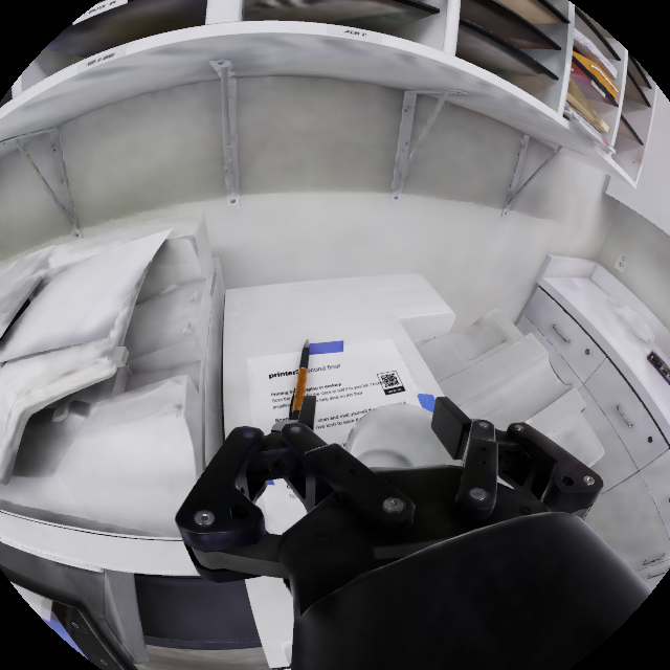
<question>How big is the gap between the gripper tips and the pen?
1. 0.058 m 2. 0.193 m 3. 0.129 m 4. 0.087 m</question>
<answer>2</answer>
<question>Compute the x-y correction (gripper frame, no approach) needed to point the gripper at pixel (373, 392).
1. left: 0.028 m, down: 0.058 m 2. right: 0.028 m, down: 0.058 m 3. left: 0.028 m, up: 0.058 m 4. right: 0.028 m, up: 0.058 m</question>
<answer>2</answer>
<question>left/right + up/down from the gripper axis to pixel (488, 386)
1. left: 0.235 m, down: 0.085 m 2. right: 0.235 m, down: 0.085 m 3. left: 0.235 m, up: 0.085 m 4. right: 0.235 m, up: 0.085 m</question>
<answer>2</answer>
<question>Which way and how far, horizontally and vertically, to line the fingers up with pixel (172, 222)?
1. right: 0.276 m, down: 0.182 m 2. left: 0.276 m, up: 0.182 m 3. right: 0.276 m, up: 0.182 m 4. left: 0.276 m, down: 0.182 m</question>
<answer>2</answer>
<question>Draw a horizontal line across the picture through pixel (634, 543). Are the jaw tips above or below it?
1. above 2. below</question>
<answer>1</answer>
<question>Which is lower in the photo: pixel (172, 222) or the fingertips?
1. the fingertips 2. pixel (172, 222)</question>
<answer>1</answer>
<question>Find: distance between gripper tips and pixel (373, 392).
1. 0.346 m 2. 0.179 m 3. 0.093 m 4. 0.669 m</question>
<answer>2</answer>
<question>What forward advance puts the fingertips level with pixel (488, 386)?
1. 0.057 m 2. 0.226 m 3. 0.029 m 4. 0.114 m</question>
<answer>2</answer>
